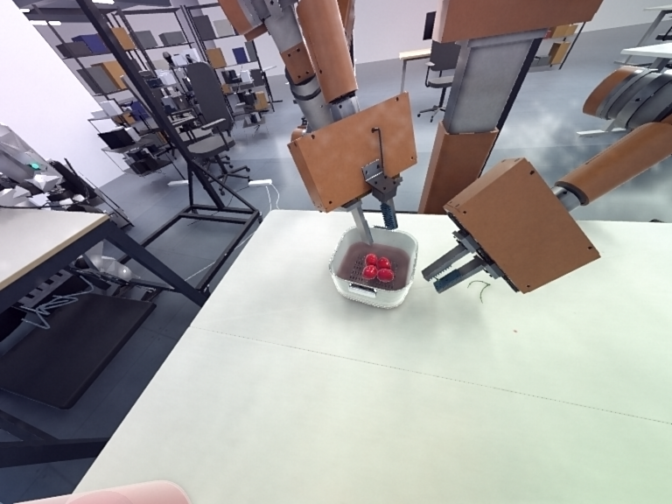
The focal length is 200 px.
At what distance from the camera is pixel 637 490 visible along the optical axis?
0.21 meters

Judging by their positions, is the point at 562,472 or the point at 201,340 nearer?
the point at 562,472

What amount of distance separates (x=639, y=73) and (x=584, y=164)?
10.0 cm

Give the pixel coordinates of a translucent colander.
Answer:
(401, 242)

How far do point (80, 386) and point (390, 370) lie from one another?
5.635ft

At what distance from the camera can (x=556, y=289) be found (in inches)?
14.25

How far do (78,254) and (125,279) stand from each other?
0.71 meters

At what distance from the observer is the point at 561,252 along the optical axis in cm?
23.9

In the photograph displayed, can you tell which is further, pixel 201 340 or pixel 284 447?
pixel 201 340

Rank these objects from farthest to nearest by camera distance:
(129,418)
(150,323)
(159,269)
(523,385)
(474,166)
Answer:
(150,323) > (159,269) > (474,166) > (129,418) > (523,385)

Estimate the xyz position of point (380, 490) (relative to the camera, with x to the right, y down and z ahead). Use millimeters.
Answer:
(52, 281, 230)

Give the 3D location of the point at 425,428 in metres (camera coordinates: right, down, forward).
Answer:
(0.119, 0.235, 0.260)

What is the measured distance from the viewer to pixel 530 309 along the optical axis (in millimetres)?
344

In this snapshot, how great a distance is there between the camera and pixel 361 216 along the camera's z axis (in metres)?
0.28

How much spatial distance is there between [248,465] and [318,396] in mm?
115

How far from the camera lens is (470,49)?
17.99 inches

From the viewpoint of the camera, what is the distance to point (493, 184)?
0.23 meters

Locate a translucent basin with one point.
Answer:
(362, 249)

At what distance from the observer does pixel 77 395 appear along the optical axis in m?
1.03
